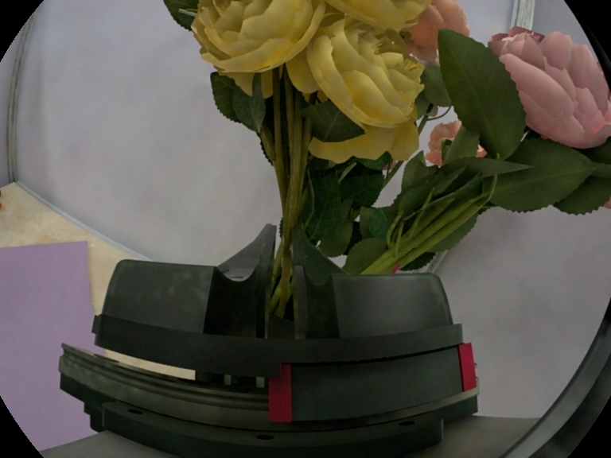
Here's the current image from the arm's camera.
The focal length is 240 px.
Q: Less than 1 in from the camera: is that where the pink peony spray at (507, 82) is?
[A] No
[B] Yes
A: [A] No
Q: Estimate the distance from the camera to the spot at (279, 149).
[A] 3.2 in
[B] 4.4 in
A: [B] 4.4 in
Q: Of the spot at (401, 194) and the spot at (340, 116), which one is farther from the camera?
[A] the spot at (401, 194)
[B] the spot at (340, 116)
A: [A] the spot at (401, 194)
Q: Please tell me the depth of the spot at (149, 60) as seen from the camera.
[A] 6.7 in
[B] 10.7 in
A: [B] 10.7 in
